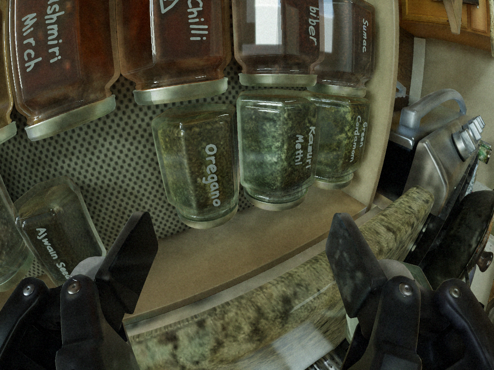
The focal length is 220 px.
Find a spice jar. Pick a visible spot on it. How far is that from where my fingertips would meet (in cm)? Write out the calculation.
Where the fingertips would meet: pixel (241, 219), depth ~ 9.8 cm
Spice jar: pixel (193, 151), depth ~ 13.6 cm
Forward = object depth - fingertip depth = 13.6 - 9.8 = 3.8 cm
Right of the fingertips ~ -3.1 cm
Down from the fingertips ~ -3.6 cm
Total distance = sqrt(forward**2 + right**2 + down**2) = sqrt(3.8**2 + (-3.1)**2 + (-3.6)**2) = 6.1 cm
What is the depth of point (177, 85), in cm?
10.7
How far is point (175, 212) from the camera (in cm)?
21.7
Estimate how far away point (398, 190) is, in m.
0.263
